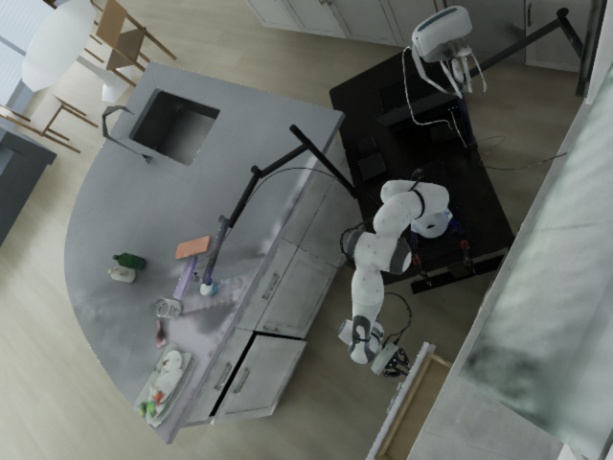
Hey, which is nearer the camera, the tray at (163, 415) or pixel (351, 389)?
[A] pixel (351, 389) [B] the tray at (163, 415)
B
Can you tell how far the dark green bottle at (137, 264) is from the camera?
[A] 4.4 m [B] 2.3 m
B
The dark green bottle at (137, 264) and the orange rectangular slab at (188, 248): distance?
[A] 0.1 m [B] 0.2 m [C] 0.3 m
C
